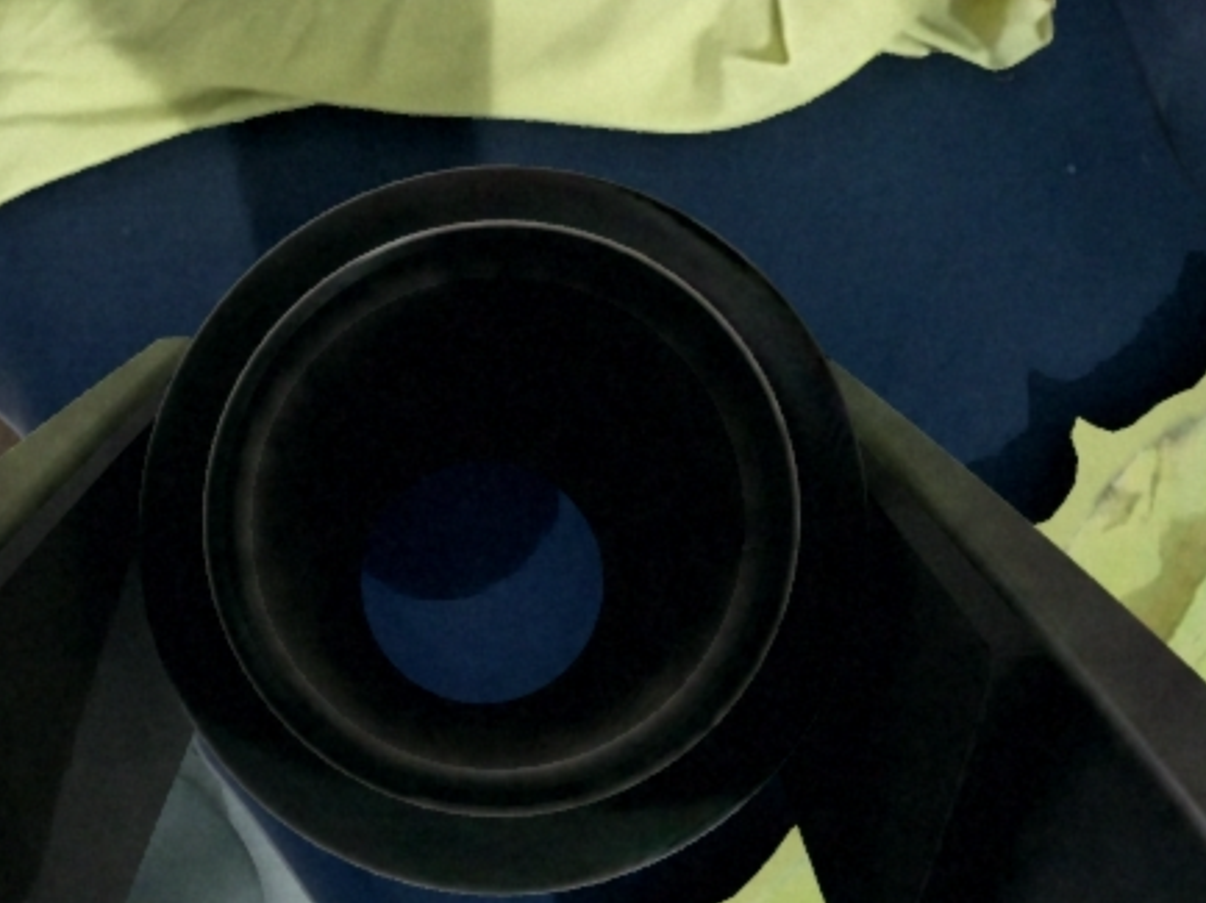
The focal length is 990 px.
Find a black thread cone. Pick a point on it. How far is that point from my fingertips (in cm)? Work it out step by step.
Where the fingertips would meet: at (486, 491), depth ≈ 9.5 cm
Black thread cone: at (640, 415), depth ≈ 8.4 cm
Forward = object depth − fingertip depth = 8.4 − 9.5 = -1.1 cm
Right of the fingertips ≈ 1.3 cm
Down from the fingertips ≈ -0.7 cm
Total distance = √(forward² + right² + down²) = √((-1.1)² + 1.3² + (-0.7)²) = 1.8 cm
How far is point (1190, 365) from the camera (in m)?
0.204
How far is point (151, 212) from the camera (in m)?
0.199
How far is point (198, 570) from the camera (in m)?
0.056
